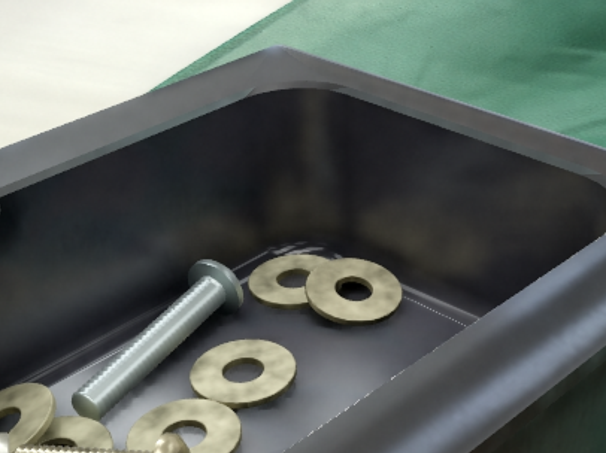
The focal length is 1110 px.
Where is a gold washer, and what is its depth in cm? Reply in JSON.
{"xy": [329, 307], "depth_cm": 19.4}
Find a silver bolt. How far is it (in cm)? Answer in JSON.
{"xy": [123, 376], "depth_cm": 17.7}
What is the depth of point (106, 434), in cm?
16.9
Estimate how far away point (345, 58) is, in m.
0.317
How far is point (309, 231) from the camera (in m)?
0.217
